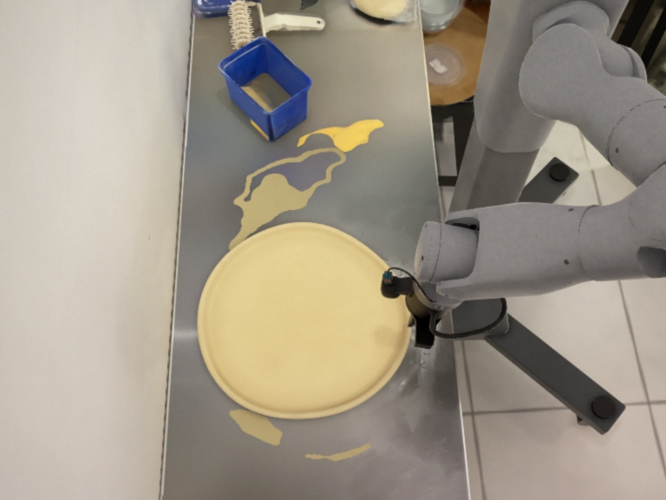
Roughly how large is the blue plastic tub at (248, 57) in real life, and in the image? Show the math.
Physical size ≈ 16.8 cm
Edge pixels: (236, 51), (300, 122)
Size in the image = √((300 − 236)² + (122 − 51)²) = 96 px
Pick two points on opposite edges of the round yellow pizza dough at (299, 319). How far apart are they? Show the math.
Physical size ≈ 33.7 cm
Edge pixels: (257, 233), (345, 410)
Size in the image = √((345 − 257)² + (410 − 233)²) = 198 px
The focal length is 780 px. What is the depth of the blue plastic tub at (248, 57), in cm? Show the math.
Depth = focal length × physical size ÷ size in the image = 780 × 16.8 ÷ 96 = 136.5 cm
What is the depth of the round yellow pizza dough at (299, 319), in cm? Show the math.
Depth = focal length × physical size ÷ size in the image = 780 × 33.7 ÷ 198 = 132.8 cm
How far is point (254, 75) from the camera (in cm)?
145.4
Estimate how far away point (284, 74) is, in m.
1.408
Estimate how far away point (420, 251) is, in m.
0.980
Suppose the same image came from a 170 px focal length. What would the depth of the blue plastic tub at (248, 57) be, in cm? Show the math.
Depth = focal length × physical size ÷ size in the image = 170 × 16.8 ÷ 96 = 29.8 cm
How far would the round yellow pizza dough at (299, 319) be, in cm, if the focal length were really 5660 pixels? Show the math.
Depth = focal length × physical size ÷ size in the image = 5660 × 33.7 ÷ 198 = 963.3 cm
